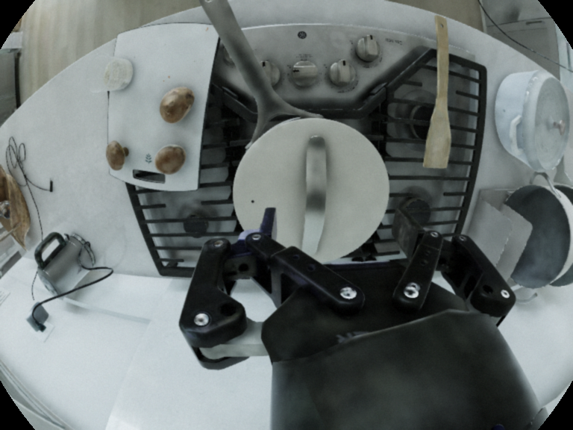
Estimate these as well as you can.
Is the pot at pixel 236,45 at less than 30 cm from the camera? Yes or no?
yes

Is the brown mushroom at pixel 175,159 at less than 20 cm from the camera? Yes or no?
no

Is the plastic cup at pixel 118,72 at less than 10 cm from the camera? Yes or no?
no

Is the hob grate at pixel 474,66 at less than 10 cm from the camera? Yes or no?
no

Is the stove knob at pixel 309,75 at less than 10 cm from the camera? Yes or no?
no

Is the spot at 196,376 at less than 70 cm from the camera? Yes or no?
yes

